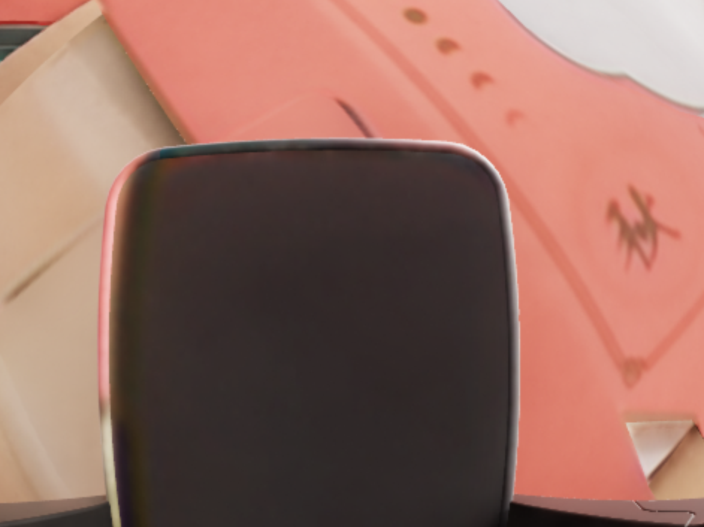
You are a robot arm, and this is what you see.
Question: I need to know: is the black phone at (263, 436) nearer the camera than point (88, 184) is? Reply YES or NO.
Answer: YES

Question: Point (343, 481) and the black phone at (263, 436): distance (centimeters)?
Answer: Around 1.6 cm

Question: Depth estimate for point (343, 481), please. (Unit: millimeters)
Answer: Around 63 mm

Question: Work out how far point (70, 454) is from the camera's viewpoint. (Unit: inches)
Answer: Around 4.2 in

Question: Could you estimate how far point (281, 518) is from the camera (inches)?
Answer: Around 2.4 in

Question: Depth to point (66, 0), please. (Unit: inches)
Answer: Around 17.6 in

